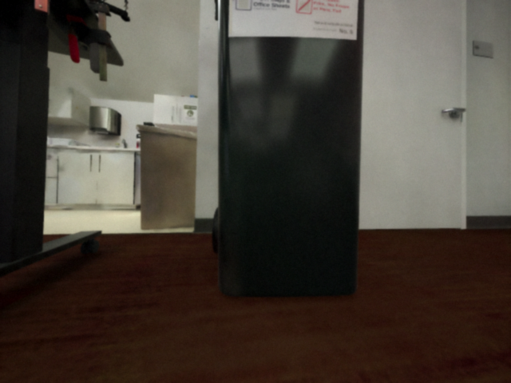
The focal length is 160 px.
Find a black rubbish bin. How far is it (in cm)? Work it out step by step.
Location: (275, 197)
Endpoints: (218, 147), (360, 149)
Apparent span = √((360 − 218)² + (149 − 147)²) = 142 px
True span ≈ 34.8 cm
Distance = focal length × true span / apparent span = 160 × 34.8 / 142 = 39.2 cm
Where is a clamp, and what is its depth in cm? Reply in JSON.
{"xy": [96, 56], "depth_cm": 53.0}
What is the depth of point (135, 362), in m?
0.242
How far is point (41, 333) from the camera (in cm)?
29.0
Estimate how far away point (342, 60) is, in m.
0.399
